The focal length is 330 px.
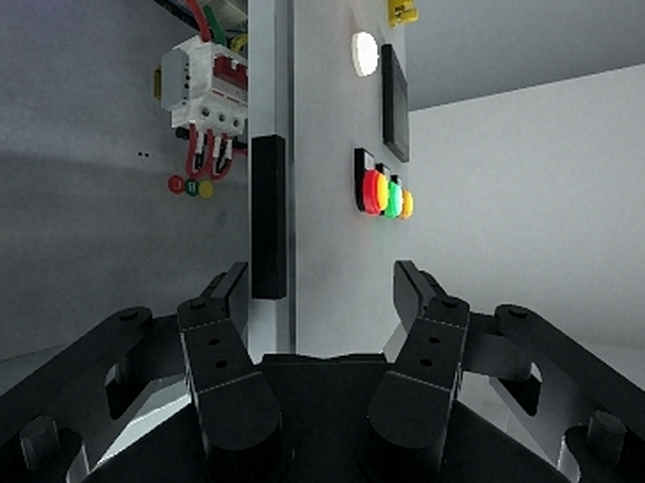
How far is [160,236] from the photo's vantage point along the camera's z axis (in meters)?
0.328

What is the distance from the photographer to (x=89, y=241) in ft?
0.909

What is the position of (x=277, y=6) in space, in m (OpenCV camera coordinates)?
(-0.018, -0.094, 0.121)

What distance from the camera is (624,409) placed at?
0.067m

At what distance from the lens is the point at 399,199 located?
253mm

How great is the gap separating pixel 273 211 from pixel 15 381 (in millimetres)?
205

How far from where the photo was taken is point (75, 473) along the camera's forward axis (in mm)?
68

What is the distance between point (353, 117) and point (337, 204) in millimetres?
65

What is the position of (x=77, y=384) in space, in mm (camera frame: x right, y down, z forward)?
(-54, 30, 77)

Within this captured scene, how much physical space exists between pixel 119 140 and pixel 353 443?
1.056 ft

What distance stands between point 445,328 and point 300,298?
65 mm

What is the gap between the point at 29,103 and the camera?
23.7 centimetres

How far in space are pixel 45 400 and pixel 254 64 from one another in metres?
0.120

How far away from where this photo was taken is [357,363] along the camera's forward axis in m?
0.083

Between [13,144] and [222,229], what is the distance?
19.6 cm

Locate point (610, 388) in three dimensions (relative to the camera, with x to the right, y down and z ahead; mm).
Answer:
(61, 30, 73)

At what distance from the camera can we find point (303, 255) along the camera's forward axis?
13.9cm

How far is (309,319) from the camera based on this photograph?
0.145 meters
